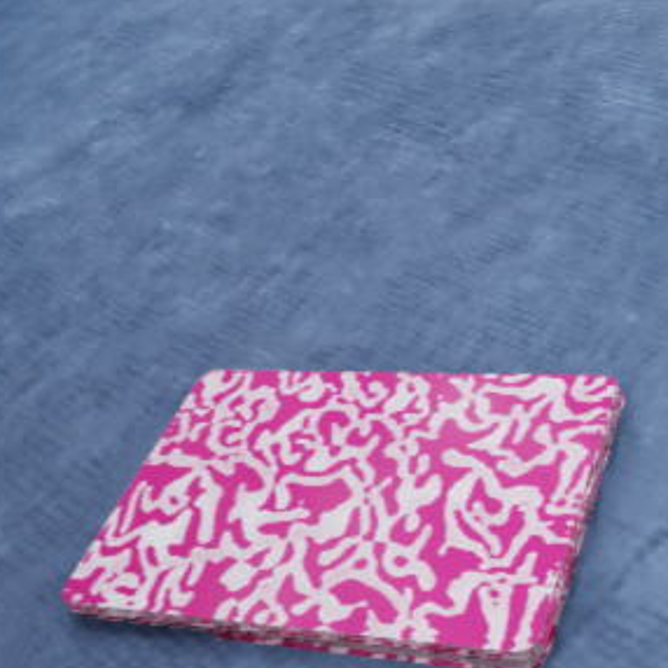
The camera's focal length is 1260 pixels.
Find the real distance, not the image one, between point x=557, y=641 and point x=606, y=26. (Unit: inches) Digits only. 7.7
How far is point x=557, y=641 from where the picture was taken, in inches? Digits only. 7.3
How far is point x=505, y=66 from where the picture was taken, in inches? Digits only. 13.0
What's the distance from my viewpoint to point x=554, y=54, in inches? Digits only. 12.8
